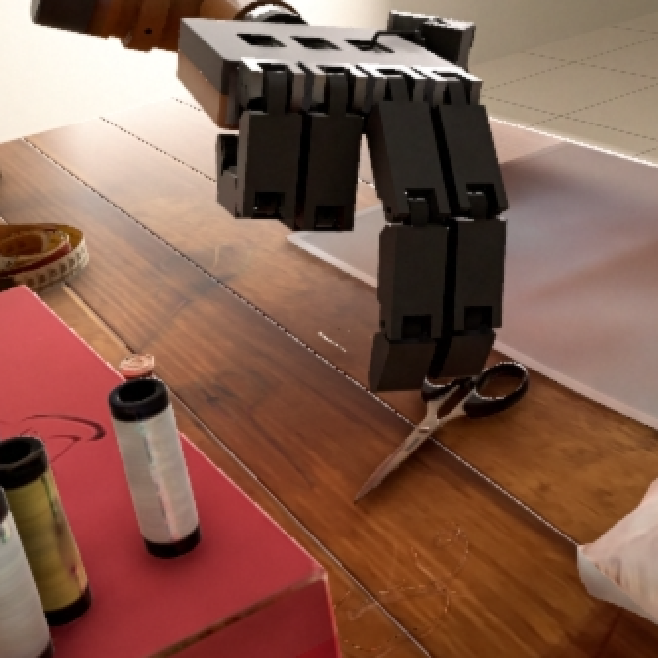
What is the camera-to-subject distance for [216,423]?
2.099 ft

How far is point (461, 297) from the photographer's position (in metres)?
0.519

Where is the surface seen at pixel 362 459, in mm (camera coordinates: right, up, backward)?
(17, -67, -589)

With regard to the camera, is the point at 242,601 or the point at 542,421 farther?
the point at 542,421

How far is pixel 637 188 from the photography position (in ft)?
2.830

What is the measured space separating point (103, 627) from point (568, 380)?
0.357 meters

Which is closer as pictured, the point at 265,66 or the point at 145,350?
the point at 265,66

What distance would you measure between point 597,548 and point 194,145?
0.786 m

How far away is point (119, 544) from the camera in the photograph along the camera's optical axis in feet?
1.214

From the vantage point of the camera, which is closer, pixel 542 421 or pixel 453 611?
pixel 453 611

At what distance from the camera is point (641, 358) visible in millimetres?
638

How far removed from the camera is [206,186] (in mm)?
1013

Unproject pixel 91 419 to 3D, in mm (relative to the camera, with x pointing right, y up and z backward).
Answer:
(-93, -36, -445)

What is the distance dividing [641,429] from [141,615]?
324mm

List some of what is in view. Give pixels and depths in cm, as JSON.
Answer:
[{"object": "black-handled scissors", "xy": [439, 394], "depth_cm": 62.3}, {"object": "white thread spool", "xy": [166, 512], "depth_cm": 35.2}, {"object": "coiled measuring tape", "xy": [32, 244], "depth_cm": 90.9}]

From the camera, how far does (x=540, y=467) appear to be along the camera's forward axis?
56.3cm

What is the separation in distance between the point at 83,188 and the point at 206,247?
23.5 centimetres

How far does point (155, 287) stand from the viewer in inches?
32.44
